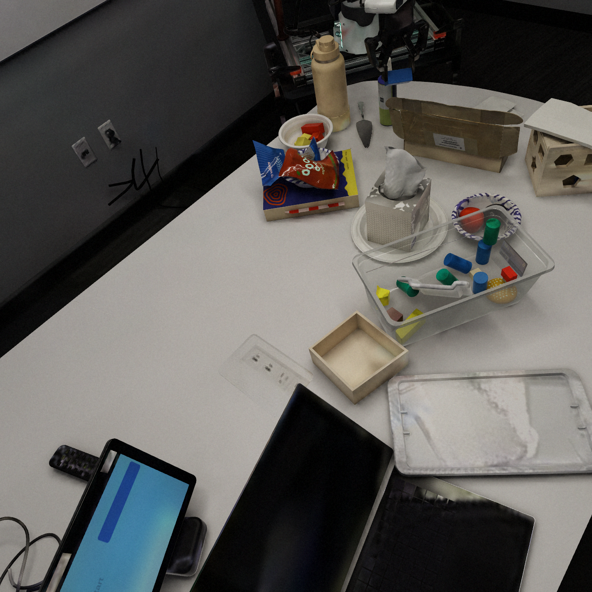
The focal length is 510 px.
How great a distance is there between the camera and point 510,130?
3.779 feet

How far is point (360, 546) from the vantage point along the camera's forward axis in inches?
32.59

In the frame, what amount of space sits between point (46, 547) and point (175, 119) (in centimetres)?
210.0

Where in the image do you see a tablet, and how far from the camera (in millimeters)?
(103, 546), 750 millimeters

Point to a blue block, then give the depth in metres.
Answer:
(400, 73), 1.167 metres

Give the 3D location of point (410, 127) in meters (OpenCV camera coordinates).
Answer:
(0.288, -0.425, 1.282)

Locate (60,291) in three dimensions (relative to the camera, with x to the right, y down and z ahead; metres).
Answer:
(-1.112, -0.021, 2.393)

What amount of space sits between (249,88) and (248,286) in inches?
77.15

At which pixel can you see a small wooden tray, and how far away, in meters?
(365,350), 1.038 meters

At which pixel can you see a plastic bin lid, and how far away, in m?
(542, 427), 0.883 m

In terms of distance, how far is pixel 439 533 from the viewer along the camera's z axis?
0.807m

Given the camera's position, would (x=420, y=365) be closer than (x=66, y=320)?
Yes

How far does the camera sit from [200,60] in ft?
8.142

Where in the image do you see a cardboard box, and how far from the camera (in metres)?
(493,149), 1.222 metres

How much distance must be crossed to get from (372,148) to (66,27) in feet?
4.512

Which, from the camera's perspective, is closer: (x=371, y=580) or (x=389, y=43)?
(x=371, y=580)

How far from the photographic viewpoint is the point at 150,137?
97.19 inches

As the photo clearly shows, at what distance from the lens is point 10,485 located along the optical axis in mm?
996

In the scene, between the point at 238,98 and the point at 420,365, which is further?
the point at 238,98

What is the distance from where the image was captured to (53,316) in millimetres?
1247

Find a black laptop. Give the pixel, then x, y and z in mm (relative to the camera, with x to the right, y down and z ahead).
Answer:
(312, 470), at (26, 278, 811)

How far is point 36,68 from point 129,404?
1.556 meters

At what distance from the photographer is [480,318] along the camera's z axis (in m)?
1.043
